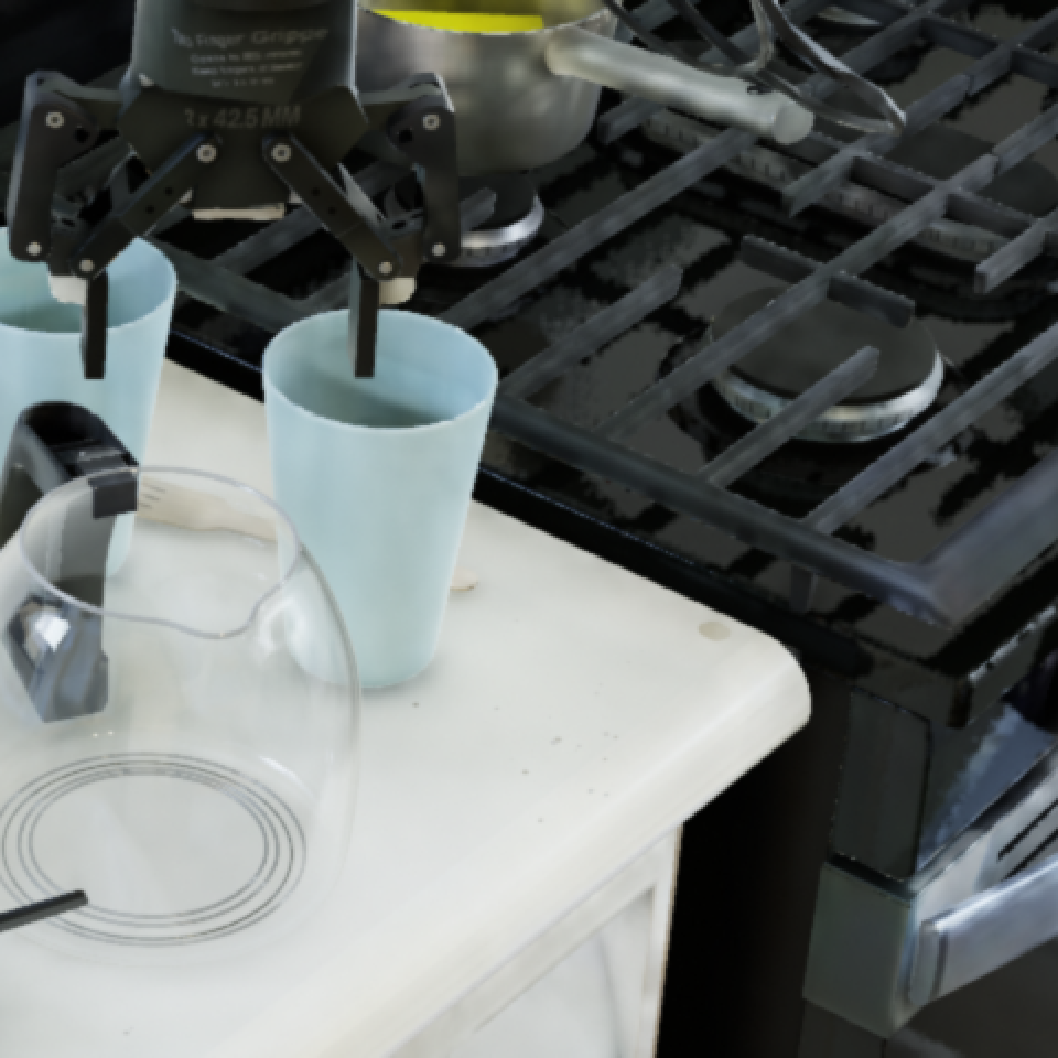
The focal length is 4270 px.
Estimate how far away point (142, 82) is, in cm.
139.6
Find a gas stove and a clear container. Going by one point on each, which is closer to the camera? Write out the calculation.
Gas stove: at (929, 594), depth ≈ 167.7 cm
Clear container: at (139, 631), depth ≈ 144.3 cm
Depths: 144.3 < 167.7
Answer: clear container
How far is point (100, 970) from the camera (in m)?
1.500
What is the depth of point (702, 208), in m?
2.062
